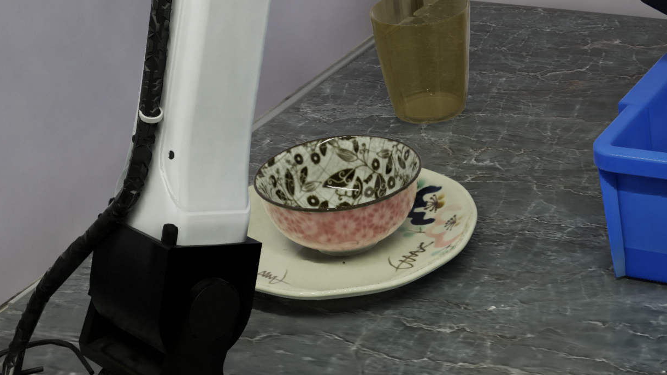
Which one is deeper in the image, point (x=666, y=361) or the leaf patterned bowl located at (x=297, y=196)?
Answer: The leaf patterned bowl located at (x=297, y=196)
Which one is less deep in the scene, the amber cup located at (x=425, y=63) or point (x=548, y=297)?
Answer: Point (x=548, y=297)
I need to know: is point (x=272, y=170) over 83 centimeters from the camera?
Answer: Yes
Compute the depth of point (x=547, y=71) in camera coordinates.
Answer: Around 139.9 centimeters
